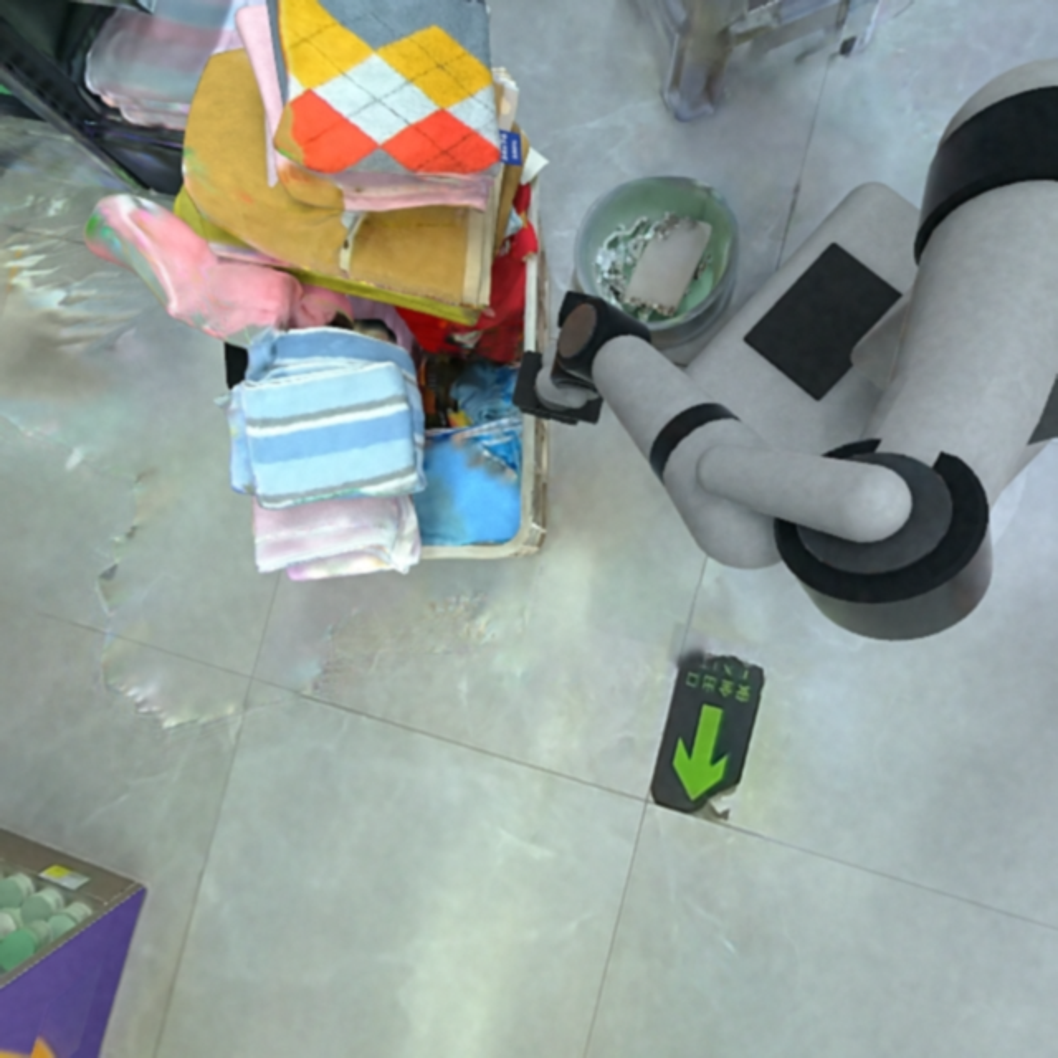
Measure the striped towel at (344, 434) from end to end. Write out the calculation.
Actual span ≈ 18.3 cm
Edge pixels: (249, 449), (413, 424)
Apparent span = √((413 − 249)² + (449 − 424)²) = 166 px
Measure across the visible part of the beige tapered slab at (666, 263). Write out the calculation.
Actual span ≈ 10.2 cm
Edge pixels: (643, 252), (692, 276)
Apparent span = √((692 − 643)² + (276 − 252)²) = 55 px
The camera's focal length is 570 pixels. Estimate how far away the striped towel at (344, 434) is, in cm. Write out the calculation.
Depth = focal length × actual span / apparent span = 570 × 18.3 / 166 = 62.8 cm
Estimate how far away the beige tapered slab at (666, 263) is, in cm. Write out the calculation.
Depth = focal length × actual span / apparent span = 570 × 10.2 / 55 = 105.7 cm
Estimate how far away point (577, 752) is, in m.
1.065
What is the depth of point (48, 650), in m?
1.209
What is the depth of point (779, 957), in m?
1.001
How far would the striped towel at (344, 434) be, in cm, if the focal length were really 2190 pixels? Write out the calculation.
Depth = focal length × actual span / apparent span = 2190 × 18.3 / 166 = 241.4 cm
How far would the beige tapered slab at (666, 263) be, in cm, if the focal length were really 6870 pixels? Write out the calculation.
Depth = focal length × actual span / apparent span = 6870 × 10.2 / 55 = 1274.1 cm
